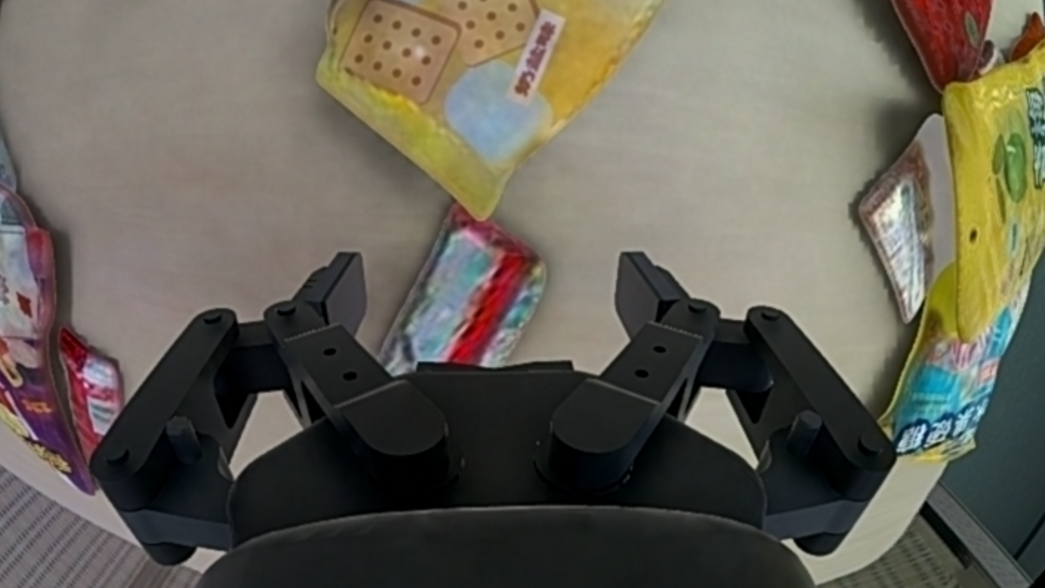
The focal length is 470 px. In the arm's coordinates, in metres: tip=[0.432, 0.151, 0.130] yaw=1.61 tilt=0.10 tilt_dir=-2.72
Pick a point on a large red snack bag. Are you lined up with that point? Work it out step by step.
Large red snack bag: pixel (939, 9)
Spot straight below the gripper: (494, 229)
Offset right in the image: about 0.238 m
Offset up in the image: about 0.129 m
Image right, in the arm's axes = (cos(yaw), sin(yaw)) = (cos(1.61), sin(1.61)) = (-0.039, 0.999)
Image up, in the arm's axes = (-sin(yaw), cos(yaw)) = (-0.999, -0.039)
Move = offset right * image right + offset up * image up = 0.238 * (-0.039, 0.999) + 0.129 * (-0.999, -0.039) = (-0.138, 0.233) m
Target = tip + move = (0.432, 0.151) + (-0.138, 0.233) = (0.294, 0.384) m
Length of the move = sqrt((-0.138)^2 + 0.233^2) = 0.271 m
Lined up (within 0.02 m)? 0.271 >= 0.02, so no
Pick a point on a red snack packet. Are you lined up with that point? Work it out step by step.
Red snack packet: pixel (86, 405)
Spot straight below the gripper: (494, 229)
Offset right in the image: about -0.305 m
Offset up in the image: about -0.133 m
Image right, in the arm's axes = (cos(yaw), sin(yaw)) = (cos(1.61), sin(1.61)) = (-0.039, 0.999)
Image up, in the arm's axes = (-sin(yaw), cos(yaw)) = (-0.999, -0.039)
Move = offset right * image right + offset up * image up = -0.305 * (-0.039, 0.999) + (-0.133) * (-0.999, -0.039) = (0.145, -0.300) m
Target = tip + move = (0.432, 0.151) + (0.145, -0.300) = (0.577, -0.149) m
Length of the move = sqrt(0.145^2 + (-0.300)^2) = 0.333 m
Lined up (within 0.02 m)? 0.333 >= 0.02, so no
